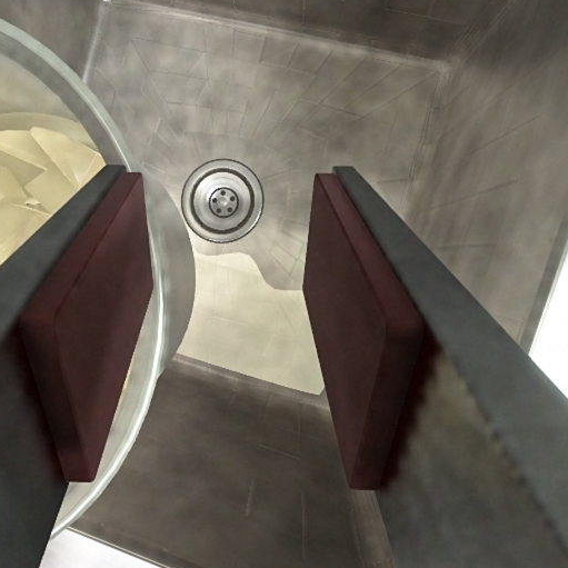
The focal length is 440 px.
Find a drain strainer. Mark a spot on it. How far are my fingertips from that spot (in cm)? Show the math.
Where the fingertips would meet: pixel (227, 233), depth ≈ 7.8 cm
Drain strainer: pixel (216, 206), depth ≈ 63.7 cm
Forward = object depth - fingertip depth = 63.7 - 7.8 = 55.9 cm
Right of the fingertips ≈ -0.9 cm
Down from the fingertips ≈ -9.0 cm
Straight-line distance = √(forward² + right² + down²) = √(55.9² + (-0.9)² + (-9.0)²) = 56.6 cm
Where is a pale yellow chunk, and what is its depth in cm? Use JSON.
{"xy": [71, 165], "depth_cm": 18.7}
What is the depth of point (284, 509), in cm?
36.7
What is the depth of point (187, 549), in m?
0.293
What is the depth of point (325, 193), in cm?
6.4
